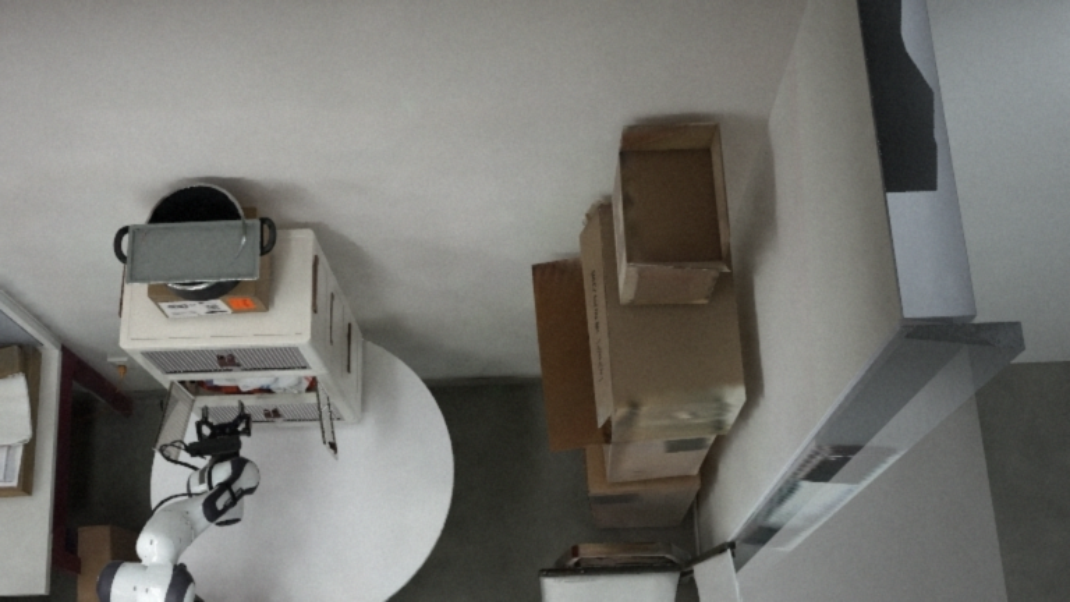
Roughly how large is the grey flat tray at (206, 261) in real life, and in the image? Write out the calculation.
True span ≈ 30.0 cm
Opposite edges: (127, 254), (258, 249)
Span in pixels = √((258 − 127)² + (254 − 249)²) = 131 px
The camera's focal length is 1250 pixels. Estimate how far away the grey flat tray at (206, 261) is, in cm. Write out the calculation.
Distance = focal length × true span ÷ span in pixels = 1250 × 30.0 ÷ 131 = 286.3 cm
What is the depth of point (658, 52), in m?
2.468
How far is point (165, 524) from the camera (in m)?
2.859
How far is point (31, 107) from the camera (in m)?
2.592
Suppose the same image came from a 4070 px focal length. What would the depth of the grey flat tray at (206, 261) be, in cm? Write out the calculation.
Distance = focal length × true span ÷ span in pixels = 4070 × 30.0 ÷ 131 = 932.1 cm
